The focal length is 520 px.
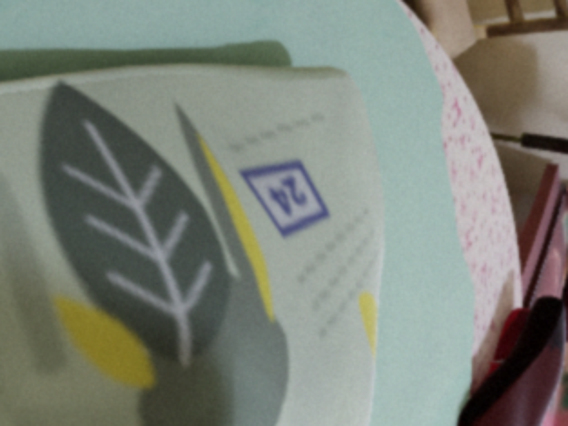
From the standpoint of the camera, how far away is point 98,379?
0.342 feet

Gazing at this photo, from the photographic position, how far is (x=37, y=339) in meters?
0.098

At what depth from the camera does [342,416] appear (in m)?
0.184

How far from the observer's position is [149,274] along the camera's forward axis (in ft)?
0.389

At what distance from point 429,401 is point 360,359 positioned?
273 millimetres

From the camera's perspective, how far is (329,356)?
17.4 cm

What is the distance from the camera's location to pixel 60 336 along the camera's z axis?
10.1cm

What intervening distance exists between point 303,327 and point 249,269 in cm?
2.9

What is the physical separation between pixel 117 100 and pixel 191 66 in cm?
4.7

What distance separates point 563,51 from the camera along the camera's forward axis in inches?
58.73

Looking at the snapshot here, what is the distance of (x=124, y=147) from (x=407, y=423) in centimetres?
34.7

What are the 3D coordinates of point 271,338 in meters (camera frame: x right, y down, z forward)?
(-0.003, 0.035, 0.143)

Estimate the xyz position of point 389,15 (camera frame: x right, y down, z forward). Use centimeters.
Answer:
(7.9, -14.4, 35.6)

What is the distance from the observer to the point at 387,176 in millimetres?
345

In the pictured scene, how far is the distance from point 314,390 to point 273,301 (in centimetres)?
3.8

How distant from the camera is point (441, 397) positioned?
0.454m

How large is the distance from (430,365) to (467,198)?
6.86 inches

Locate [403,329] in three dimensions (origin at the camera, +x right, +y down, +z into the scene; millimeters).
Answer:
(91, 83, 373)
